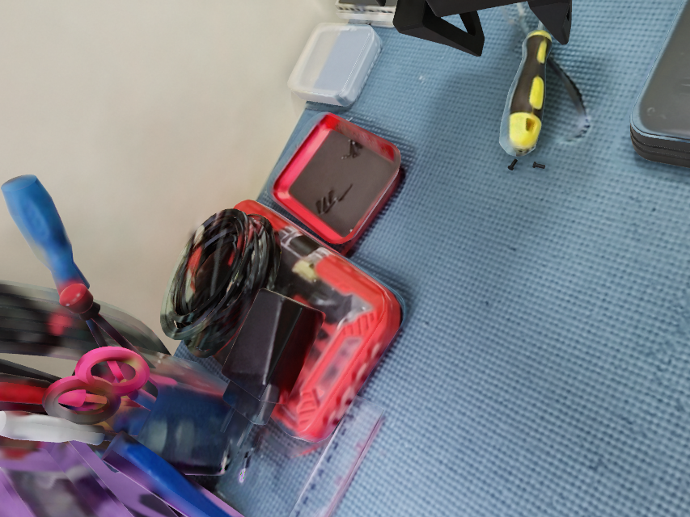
Question: How far apart are the red tool case at x=354, y=313 and the coiled black cable at x=214, y=268 in real space, point to point?
Answer: about 12.0 cm

Question: Farther one, the coiled black cable at x=214, y=268 or the black wall charger at x=268, y=327?
Answer: the coiled black cable

Question: Find the depth of the clear ruler at x=319, y=484.
Answer: about 36.4 cm

Question: For this image, determine the depth of the red tool case at x=354, y=313.
Answer: about 36.8 cm

Question: Judging from the image, how far is the clear ruler at x=319, y=484 from the clear plastic box at x=337, y=76?
Answer: about 30.6 cm

Question: Camera distance of pixel x=185, y=436?
Answer: about 36.7 cm

Question: Camera-to-pixel x=376, y=335 range?
Answer: about 35.9 cm

Question: What is the depth separation between pixel x=368, y=404 and the clear plastic box at x=337, y=76, the farther of the two?
Answer: about 9.6 cm

